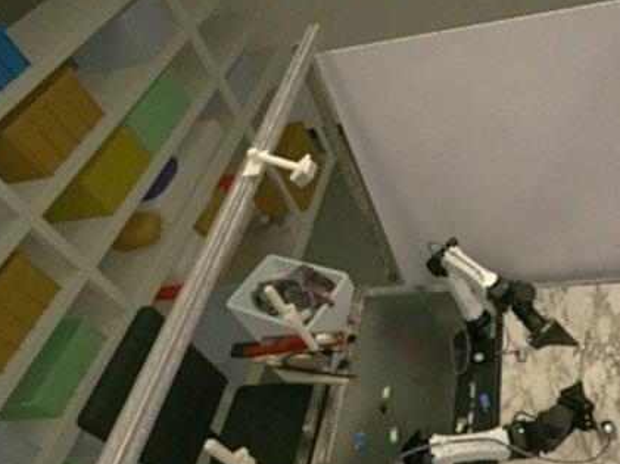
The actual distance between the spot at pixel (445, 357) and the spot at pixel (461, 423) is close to 0.9 feet.
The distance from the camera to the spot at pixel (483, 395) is 5.2 feet.
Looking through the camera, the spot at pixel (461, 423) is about 5.0 feet away.
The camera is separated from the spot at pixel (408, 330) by 6.3 feet.
